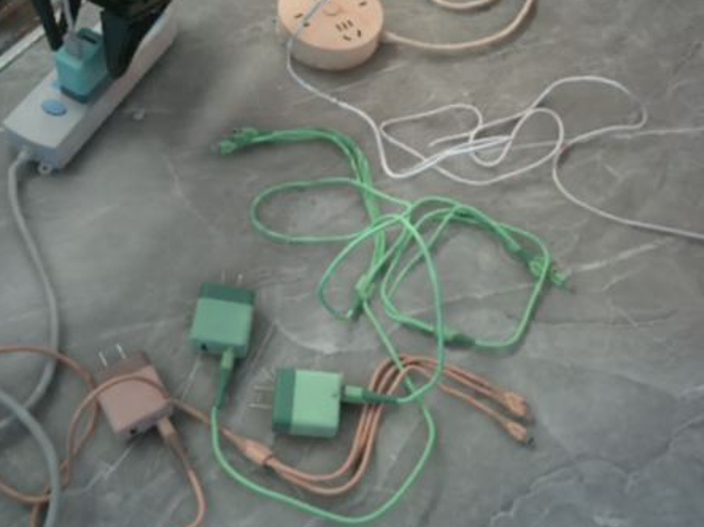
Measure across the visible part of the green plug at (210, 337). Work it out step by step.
Physical size ≈ 4.0 cm
Edge pixels: (190, 334), (247, 345)
Size in the image = √((247 − 190)² + (345 − 334)²) = 58 px
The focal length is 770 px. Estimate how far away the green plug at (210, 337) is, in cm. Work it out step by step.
Depth = focal length × physical size ÷ size in the image = 770 × 4.0 ÷ 58 = 53.1 cm
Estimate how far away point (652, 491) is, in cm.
55.8
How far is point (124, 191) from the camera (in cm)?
62.2
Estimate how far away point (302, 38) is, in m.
0.696
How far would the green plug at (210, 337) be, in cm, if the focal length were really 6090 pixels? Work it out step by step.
Depth = focal length × physical size ÷ size in the image = 6090 × 4.0 ÷ 58 = 420.0 cm
